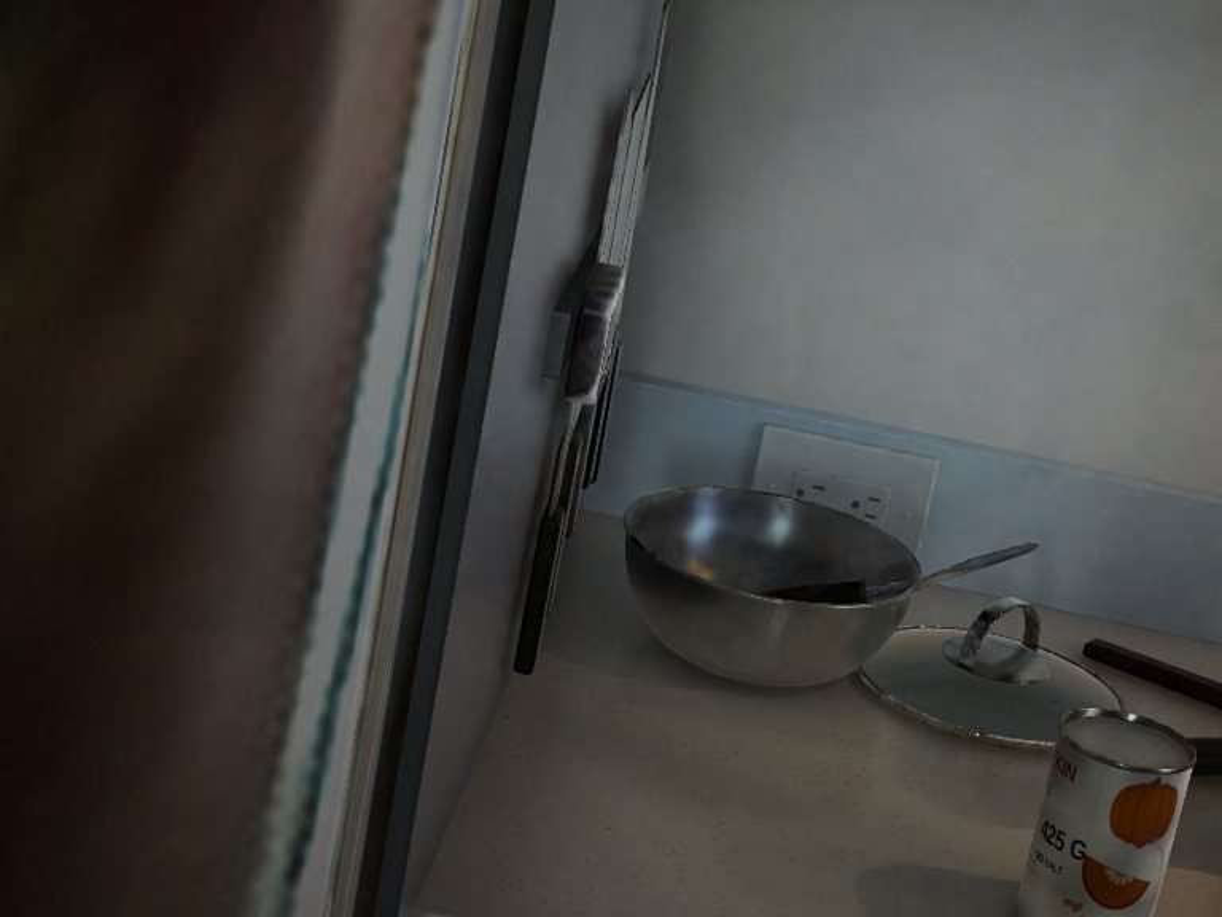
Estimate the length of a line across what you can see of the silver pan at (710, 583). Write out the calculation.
Actual size ≈ 17.6 cm
Edges: (625, 560), (903, 616)
Apparent size = √((903 - 625)² + (616 - 560)²) = 284 px
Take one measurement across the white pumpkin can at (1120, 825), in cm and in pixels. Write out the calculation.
Actual size ≈ 7.3 cm
Edges: (1040, 806), (1174, 838)
Apparent size = √((1174 - 1040)² + (838 - 806)²) = 138 px
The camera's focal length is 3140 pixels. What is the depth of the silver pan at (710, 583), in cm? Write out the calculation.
Depth = focal length × actual size / apparent size = 3140 × 17.6 / 284 = 194.6 cm
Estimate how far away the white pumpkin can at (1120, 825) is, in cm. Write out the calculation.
Depth = focal length × actual size / apparent size = 3140 × 7.3 / 138 = 166.1 cm
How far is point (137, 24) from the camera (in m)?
1.25
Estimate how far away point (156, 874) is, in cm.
138.0
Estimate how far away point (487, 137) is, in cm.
143.4
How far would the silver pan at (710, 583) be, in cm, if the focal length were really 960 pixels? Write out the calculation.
Depth = focal length × actual size / apparent size = 960 × 17.6 / 284 = 59.5 cm
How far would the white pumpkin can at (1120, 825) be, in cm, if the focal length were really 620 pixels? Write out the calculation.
Depth = focal length × actual size / apparent size = 620 × 7.3 / 138 = 32.8 cm
